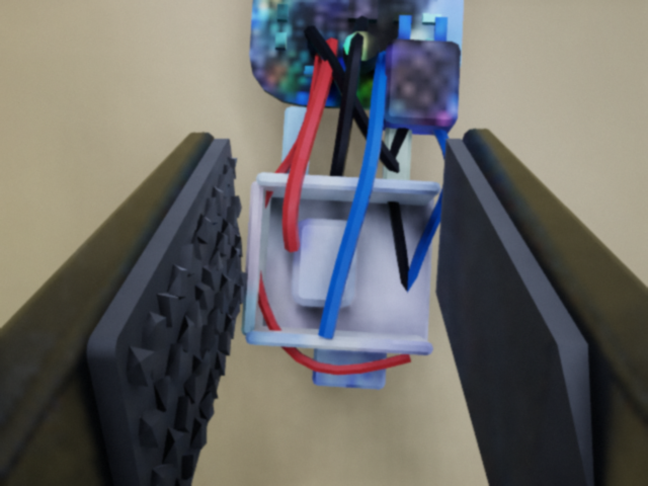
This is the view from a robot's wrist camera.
[request] The circuit board assembly @ [322, 270] — depth? Use a full sentence.
[reply] The circuit board assembly @ [322, 270] sits 9.9 cm from the camera.
[request] Depth-wise, which is further back, the surface at [270, 422] or the surface at [271, 269]? Use a full sentence.
[reply] Between the surface at [270, 422] and the surface at [271, 269], the greater distance from the camera belongs to the surface at [270, 422].
[request] Give the depth of the surface at [414, 295] relative to the camera. Use a full sentence.
[reply] The range from the camera to the surface at [414, 295] is 10.6 cm.
[request] What's the spatial distance between the circuit board assembly @ [322, 270] and the surface at [149, 20]? Use a full sentence.
[reply] The 3D distance between the circuit board assembly @ [322, 270] and the surface at [149, 20] comes to 9.2 cm.
[request] Estimate the camera's range to the surface at [175, 199]. Use a full sentence.
[reply] From the viewpoint of this photo, the surface at [175, 199] is 6.6 cm away.
[request] Can you tell how far the surface at [145, 175] is from the camera? Use a full sentence.
[reply] The camera sees the surface at [145, 175] at a depth of 15.2 cm.
[request] depth of the surface at [281, 352]
Use a full sentence.
[reply] The surface at [281, 352] lies at roughly 14.8 cm from the camera.
